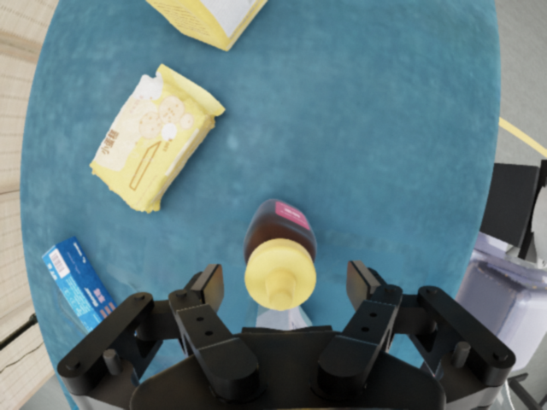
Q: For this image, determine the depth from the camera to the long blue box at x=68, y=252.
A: 27.7 cm
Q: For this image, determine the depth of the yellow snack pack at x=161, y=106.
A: 22.3 cm
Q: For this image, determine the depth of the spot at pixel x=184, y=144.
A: 23.3 cm
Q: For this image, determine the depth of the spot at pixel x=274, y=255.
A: 14.1 cm
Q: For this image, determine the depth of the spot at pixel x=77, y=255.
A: 29.0 cm
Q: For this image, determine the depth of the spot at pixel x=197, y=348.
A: 6.2 cm
